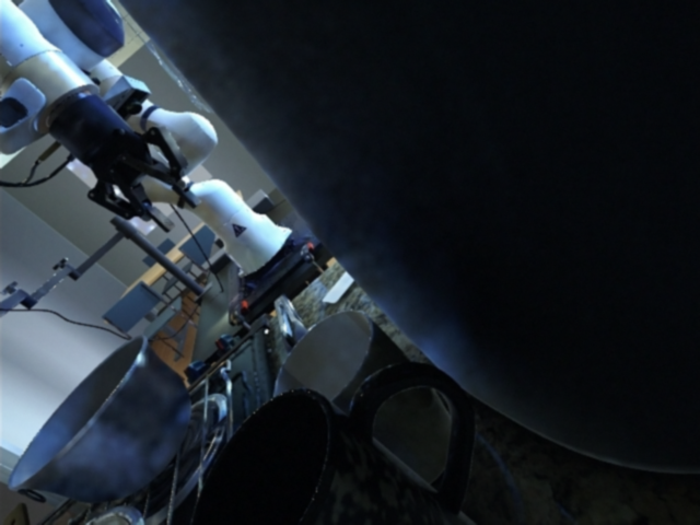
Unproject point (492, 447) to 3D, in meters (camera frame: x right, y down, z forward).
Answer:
(0.103, 0.133, 0.273)

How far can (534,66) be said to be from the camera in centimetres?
9.3

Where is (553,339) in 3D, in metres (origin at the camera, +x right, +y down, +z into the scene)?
(0.080, 0.030, 0.150)

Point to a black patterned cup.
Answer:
(335,485)

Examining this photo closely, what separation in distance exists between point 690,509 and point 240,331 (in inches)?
32.04

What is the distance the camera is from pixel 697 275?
11.8 cm

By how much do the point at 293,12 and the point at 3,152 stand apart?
20.24 inches

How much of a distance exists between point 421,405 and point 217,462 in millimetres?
135

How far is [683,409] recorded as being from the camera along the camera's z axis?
155 mm

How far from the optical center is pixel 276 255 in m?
1.004

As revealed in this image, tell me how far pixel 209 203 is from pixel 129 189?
16.81 inches

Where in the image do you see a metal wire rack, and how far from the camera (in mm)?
[230,433], 445 mm

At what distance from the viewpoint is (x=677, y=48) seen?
90 mm

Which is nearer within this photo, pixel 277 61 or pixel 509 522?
pixel 277 61

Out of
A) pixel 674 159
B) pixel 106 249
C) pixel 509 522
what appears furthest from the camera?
pixel 106 249

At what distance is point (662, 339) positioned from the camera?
0.134m

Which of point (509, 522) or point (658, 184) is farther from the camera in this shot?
point (509, 522)

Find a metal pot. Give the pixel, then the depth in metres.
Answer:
[101,435], 0.396 metres

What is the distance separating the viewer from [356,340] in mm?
311

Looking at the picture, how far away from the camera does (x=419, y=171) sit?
0.401ft
